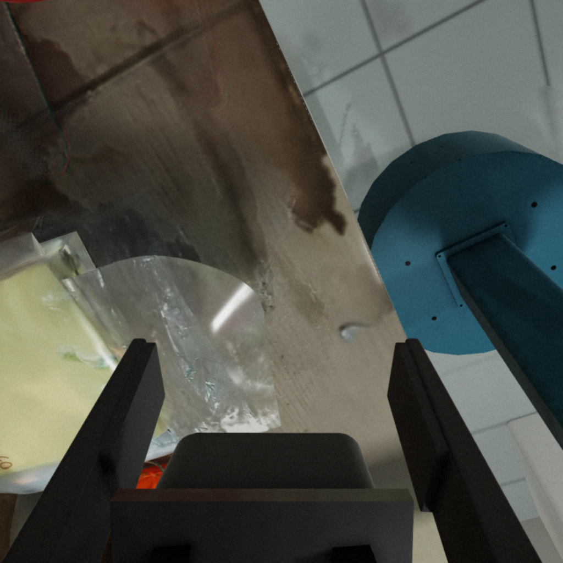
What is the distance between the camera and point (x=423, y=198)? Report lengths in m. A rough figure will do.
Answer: 1.01 meters
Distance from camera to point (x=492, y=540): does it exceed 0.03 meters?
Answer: Yes
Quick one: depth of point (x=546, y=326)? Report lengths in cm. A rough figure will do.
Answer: 76 centimeters
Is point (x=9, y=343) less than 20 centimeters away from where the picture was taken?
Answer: No
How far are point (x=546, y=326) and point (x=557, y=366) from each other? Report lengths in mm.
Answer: 93 millimeters
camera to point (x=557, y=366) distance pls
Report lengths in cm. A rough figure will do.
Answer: 68 centimeters
